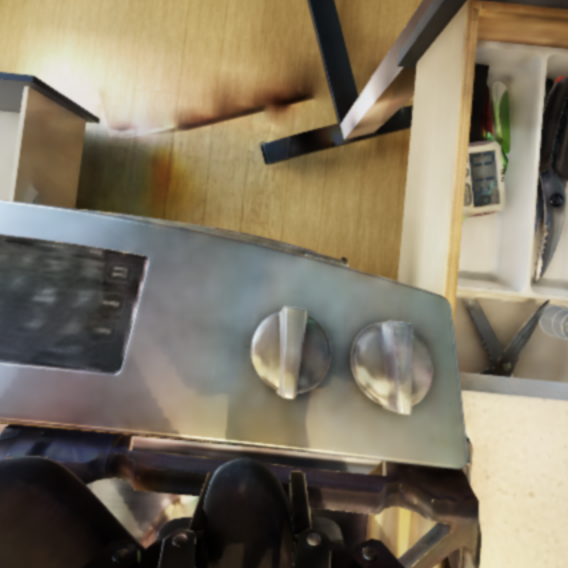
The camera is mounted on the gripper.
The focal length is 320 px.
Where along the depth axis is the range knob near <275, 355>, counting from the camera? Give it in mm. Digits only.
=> 220
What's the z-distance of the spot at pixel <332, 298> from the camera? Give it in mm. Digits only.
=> 245
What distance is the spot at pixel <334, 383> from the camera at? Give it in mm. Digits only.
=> 235
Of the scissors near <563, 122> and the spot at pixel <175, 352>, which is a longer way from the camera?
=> scissors near <563, 122>
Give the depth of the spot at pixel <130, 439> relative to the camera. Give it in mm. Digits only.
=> 238
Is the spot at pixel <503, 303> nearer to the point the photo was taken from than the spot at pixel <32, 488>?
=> No
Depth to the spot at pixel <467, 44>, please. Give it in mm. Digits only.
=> 271
